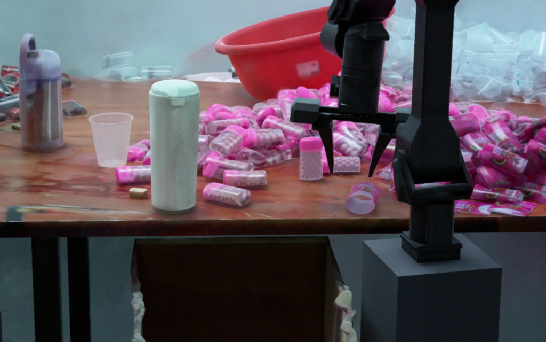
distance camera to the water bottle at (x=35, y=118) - 7.9 feet.
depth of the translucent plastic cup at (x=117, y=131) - 7.6 feet.
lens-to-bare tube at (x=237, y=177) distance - 7.3 feet.
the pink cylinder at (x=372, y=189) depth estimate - 7.1 feet.
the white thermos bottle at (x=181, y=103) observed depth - 6.8 feet.
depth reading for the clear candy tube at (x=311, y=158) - 7.4 feet.
